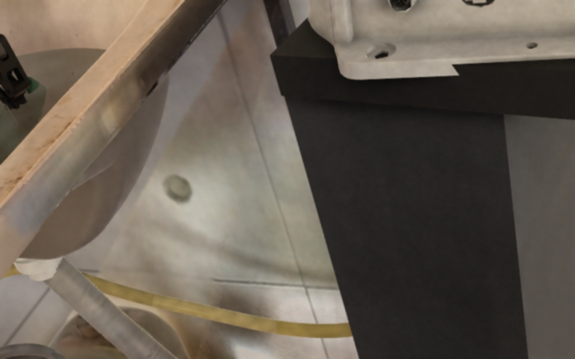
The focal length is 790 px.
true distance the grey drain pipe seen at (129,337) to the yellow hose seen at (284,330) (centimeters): 18.7
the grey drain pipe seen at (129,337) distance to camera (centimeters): 94.9
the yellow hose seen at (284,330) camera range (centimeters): 97.7
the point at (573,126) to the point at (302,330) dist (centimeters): 49.5
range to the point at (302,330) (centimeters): 96.5
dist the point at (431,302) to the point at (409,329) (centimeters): 4.2
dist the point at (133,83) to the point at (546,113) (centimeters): 27.6
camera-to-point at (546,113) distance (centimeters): 39.3
